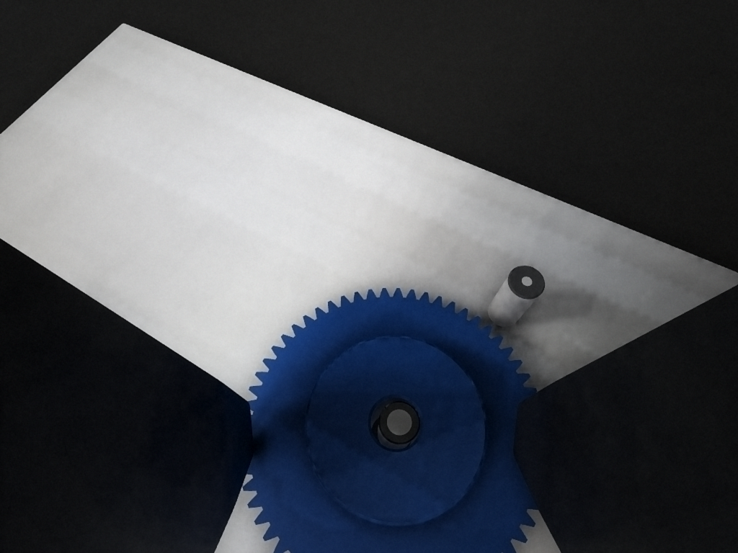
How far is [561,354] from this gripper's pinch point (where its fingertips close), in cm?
4.8

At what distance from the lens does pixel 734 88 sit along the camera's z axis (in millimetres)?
153

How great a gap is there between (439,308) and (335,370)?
0.030 m

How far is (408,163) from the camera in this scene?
133 millimetres

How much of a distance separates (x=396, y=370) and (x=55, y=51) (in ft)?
0.550

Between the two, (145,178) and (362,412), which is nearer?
(362,412)

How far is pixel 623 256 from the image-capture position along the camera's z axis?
120mm

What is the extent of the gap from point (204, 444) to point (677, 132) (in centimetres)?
16.0

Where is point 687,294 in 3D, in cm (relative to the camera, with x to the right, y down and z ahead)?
(8.0, 0.4, 11.6)

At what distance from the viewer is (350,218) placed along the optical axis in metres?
0.125

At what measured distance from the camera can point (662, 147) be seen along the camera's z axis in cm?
14.3

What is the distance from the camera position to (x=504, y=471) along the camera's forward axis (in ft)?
0.294

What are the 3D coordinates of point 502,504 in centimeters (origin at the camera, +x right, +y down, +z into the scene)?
(2.5, 4.3, 8.7)

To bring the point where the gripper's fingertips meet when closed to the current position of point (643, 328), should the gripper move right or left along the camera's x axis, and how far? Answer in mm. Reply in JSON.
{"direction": "right", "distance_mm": 64}

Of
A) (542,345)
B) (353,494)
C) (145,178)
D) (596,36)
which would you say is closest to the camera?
(353,494)

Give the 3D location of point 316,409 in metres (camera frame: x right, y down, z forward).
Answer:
(-0.010, 0.024, 0.085)

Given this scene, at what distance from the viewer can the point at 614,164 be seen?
0.460 ft

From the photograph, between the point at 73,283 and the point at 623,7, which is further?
the point at 623,7

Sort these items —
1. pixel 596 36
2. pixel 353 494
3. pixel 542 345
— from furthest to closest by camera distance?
pixel 596 36
pixel 542 345
pixel 353 494

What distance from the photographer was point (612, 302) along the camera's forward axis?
115mm

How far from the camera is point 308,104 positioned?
14.2cm

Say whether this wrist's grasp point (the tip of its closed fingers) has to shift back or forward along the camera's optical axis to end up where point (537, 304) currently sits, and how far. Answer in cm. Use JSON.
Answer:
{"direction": "forward", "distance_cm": 2.5}

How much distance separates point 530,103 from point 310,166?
76 millimetres

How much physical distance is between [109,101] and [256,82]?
0.150 ft

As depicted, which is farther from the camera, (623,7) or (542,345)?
(623,7)

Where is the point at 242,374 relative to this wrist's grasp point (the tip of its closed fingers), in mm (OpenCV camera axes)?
(-32, -6, 18)

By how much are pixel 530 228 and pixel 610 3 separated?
0.110m
